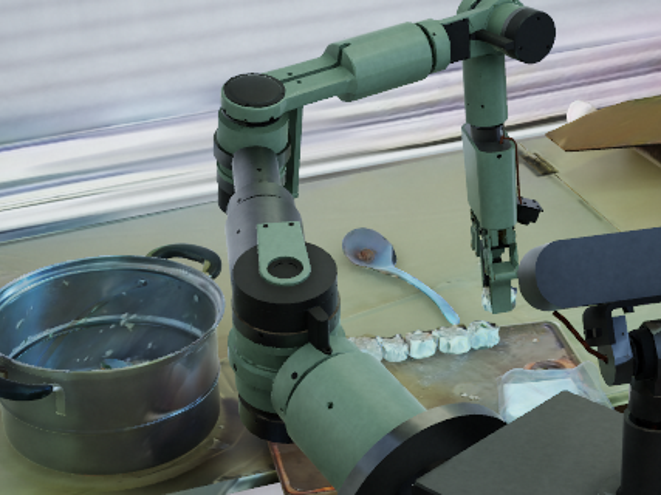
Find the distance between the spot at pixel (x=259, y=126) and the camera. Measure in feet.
From where the picture was taken, the spot at pixel (x=259, y=126) is about 6.3 ft away.

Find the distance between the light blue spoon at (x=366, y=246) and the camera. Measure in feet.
From where the picture was taken, the light blue spoon at (x=366, y=246) is about 8.2 ft away.

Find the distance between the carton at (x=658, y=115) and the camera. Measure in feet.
From where the picture was taken, the carton at (x=658, y=115) is about 8.9 ft away.

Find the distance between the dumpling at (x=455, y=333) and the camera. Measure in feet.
From where the picture was taken, the dumpling at (x=455, y=333) is about 7.4 ft away.

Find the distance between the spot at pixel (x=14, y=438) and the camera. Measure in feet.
From where the picture was taken, the spot at pixel (x=14, y=438) is about 6.8 ft away.

